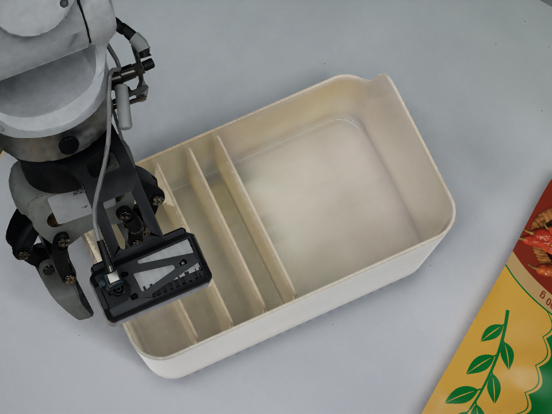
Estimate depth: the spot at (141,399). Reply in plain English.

The distance between the camera and the spot at (141,399) comes out to 163 centimetres.

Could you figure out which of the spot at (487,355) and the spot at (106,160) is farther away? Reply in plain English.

Of the spot at (487,355) and the spot at (106,160), the one farther from the camera is the spot at (487,355).

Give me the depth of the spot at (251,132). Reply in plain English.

In this image, the depth of the spot at (251,132) is roughly 165 centimetres.

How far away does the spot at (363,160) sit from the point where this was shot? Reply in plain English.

The camera sees the spot at (363,160) at a depth of 168 centimetres.

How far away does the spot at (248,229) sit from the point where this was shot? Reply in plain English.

The distance from the camera to the spot at (248,229) is 165 centimetres.

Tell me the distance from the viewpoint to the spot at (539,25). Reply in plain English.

Measured from the camera, the spot at (539,25) is 172 centimetres away.

